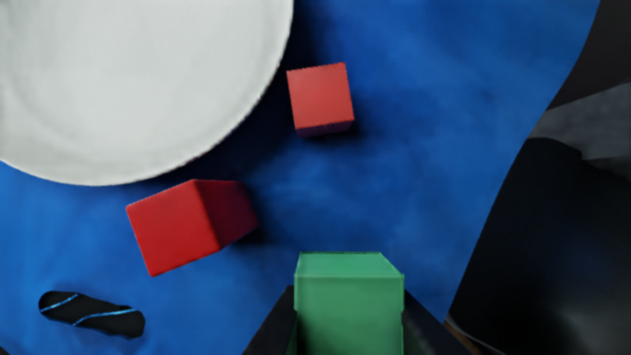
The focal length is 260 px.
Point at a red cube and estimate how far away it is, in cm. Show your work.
Pixel: (315, 114)
Edge pixels: (315, 66), (326, 133)
Apparent span = √((326 − 315)² + (133 − 66)²) = 68 px
True span ≈ 3.7 cm
Distance from the camera = focal length × true span ÷ apparent span = 260 × 3.7 ÷ 68 = 14.1 cm
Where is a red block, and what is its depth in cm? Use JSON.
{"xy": [178, 217], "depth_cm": 9.8}
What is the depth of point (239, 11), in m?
0.159
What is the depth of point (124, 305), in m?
0.154
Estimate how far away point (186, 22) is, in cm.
15.8
